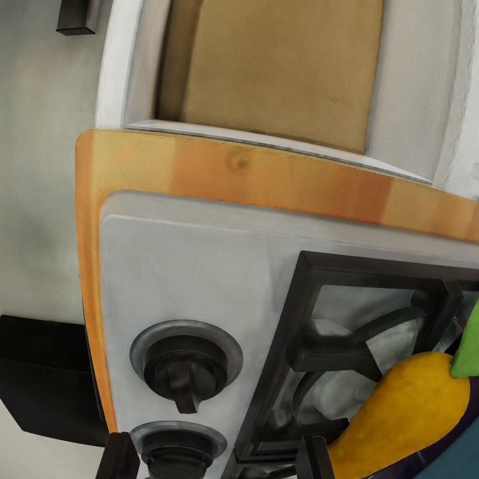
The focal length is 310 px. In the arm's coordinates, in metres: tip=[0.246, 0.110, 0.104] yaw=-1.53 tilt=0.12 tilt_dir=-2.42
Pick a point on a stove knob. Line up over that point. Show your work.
Stove knob: pixel (173, 466)
Where the gripper would land: (213, 385)
Offset right in the picture ≈ -0.026 m
Offset up in the picture ≈ -0.067 m
Picture right, in the arm's axes = (cos(yaw), sin(yaw)) = (cos(-1.53), sin(-1.53)) = (0.041, -0.999)
Picture up, in the arm's axes = (-sin(yaw), cos(yaw)) = (0.999, 0.041)
Move = offset right × picture right + offset up × picture up = -0.026 × (0.041, -0.999) + (-0.067) × (0.999, 0.041) = (-0.068, 0.023) m
New position = tip + move = (0.246, 0.110) + (-0.068, 0.023) = (0.178, 0.133) m
Length of the move = √((-0.068)² + 0.023²) = 0.072 m
Already lined up (within 0.02 m)? 0.072 ≥ 0.02, so no
